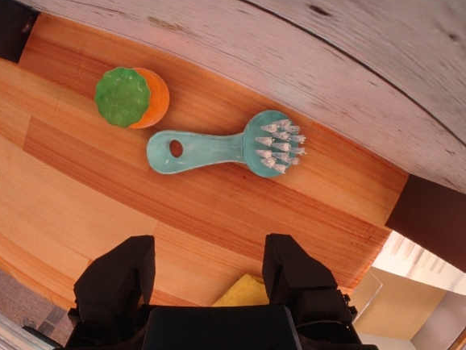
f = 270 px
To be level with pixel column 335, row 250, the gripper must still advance 2 in.
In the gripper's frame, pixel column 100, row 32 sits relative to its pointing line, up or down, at 5 in up.
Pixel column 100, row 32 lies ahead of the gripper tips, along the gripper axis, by 3 in.
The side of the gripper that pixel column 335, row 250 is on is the right.
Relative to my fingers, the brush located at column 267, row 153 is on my right.
